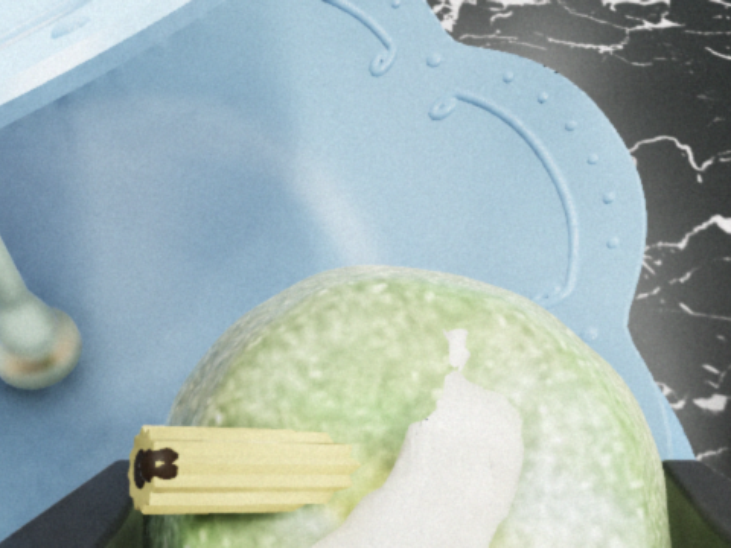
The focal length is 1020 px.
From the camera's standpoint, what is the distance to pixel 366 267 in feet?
0.333

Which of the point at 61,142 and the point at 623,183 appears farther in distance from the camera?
the point at 61,142

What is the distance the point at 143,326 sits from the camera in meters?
0.176

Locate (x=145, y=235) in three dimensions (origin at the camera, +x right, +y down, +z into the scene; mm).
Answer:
(-41, -7, 189)

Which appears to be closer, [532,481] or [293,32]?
[532,481]

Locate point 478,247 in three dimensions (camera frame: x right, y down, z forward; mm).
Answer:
(19, -5, 174)

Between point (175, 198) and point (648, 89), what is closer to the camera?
point (175, 198)

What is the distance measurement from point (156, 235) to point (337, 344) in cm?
10.9

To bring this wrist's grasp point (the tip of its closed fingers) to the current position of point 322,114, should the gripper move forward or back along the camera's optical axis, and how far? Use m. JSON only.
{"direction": "forward", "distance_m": 0.095}

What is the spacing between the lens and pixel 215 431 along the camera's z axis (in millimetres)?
79

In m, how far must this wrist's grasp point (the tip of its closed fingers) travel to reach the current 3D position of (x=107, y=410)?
0.075

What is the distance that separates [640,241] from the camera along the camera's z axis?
0.157 m

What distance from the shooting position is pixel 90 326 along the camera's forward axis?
0.177m

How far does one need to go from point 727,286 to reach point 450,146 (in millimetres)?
156

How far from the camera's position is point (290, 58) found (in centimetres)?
20.7

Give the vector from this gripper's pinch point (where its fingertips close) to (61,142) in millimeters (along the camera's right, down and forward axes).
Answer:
(-65, -51, 100)

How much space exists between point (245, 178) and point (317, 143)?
0.051ft

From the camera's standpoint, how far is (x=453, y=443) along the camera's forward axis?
0.080 m

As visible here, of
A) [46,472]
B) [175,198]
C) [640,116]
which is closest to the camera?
[46,472]

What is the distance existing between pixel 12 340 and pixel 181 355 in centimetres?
2.7

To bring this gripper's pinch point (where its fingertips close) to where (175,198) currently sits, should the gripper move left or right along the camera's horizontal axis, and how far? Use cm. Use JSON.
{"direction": "left", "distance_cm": 3.9}

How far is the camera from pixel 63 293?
18.2 cm

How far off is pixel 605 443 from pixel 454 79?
0.388 feet

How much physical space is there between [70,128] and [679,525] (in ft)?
0.502

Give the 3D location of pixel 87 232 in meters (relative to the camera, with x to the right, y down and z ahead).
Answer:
(-0.052, -0.008, 0.191)

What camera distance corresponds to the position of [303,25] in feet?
0.685

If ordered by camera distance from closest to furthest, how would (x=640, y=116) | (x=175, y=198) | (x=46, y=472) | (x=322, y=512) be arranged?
(x=322, y=512), (x=46, y=472), (x=175, y=198), (x=640, y=116)
